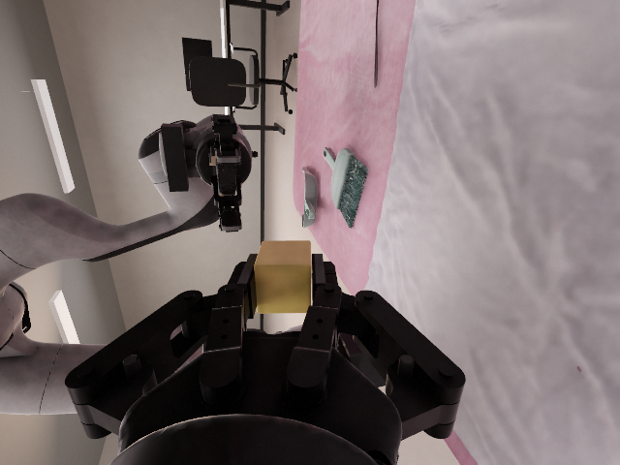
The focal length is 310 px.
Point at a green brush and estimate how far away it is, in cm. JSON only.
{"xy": [353, 169], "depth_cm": 54.4}
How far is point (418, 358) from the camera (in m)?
0.109
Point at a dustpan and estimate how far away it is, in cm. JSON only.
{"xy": [310, 209], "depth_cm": 67.7}
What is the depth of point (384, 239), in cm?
44.9
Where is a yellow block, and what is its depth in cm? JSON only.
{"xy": [284, 283], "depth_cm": 17.0}
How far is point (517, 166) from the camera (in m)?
0.245
